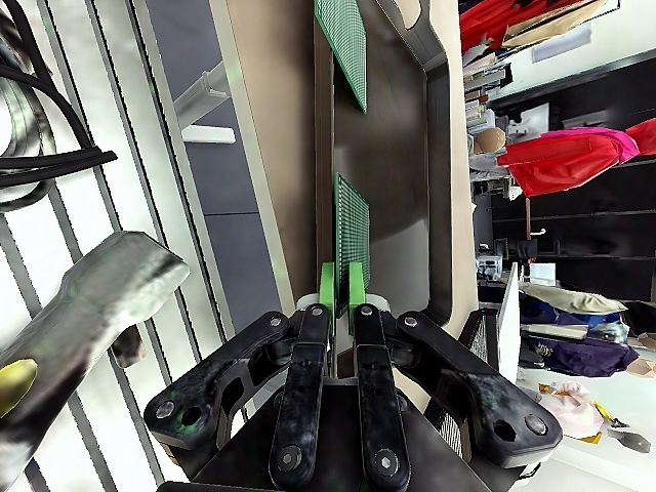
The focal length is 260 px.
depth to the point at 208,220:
1042 mm
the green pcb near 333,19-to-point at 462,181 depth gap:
403 mm
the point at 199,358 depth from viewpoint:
275 mm
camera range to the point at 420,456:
73 mm
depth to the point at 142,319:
191 mm
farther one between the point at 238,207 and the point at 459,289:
the point at 238,207
